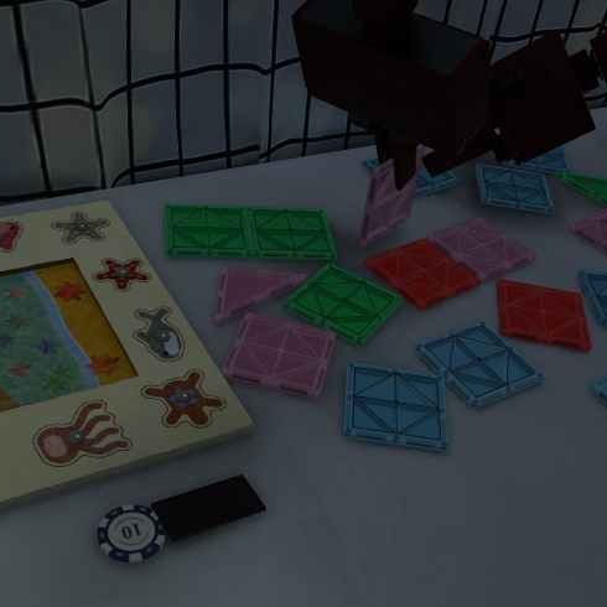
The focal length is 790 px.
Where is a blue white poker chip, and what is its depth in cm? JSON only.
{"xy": [131, 537], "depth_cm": 46.8}
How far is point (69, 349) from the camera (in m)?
0.57
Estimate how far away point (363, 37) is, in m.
0.55
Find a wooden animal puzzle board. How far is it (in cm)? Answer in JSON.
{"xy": [13, 364], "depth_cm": 55.7}
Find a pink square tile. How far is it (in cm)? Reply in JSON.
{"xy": [387, 207], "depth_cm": 69.5}
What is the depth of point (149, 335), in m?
0.59
